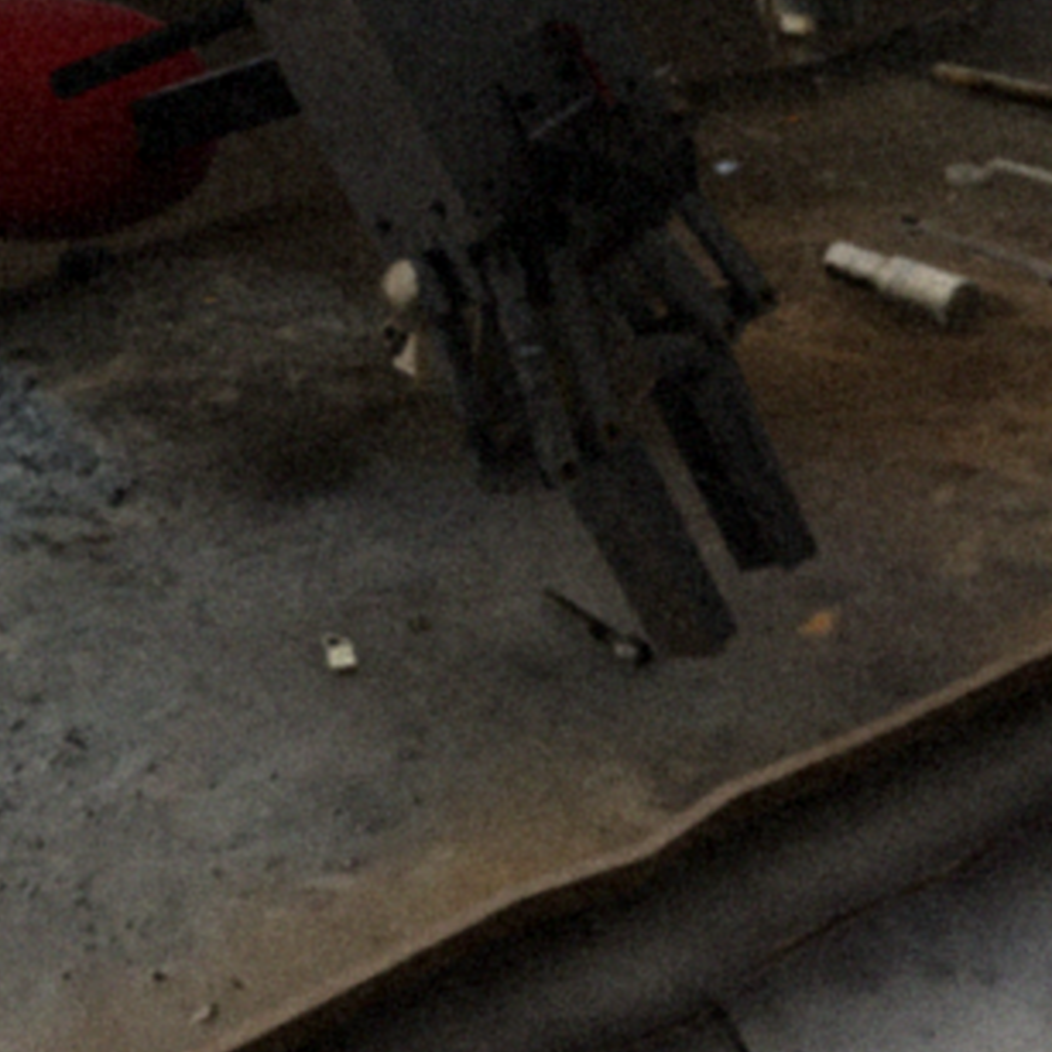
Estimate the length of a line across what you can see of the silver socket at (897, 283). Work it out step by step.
Real size: about 7.6 cm
Endpoints: (825, 259), (979, 310)
Size in the image = sqrt((979 - 825)^2 + (310 - 259)^2) = 162 px
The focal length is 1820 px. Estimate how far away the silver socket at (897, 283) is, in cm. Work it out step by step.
Depth = focal length * real size / size in the image = 1820 * 7.6 / 162 = 85.4 cm
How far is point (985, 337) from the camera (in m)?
0.79
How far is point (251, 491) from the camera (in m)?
0.71
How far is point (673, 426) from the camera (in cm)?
51.1
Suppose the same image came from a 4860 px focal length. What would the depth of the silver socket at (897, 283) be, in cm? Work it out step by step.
Depth = focal length * real size / size in the image = 4860 * 7.6 / 162 = 228.0 cm
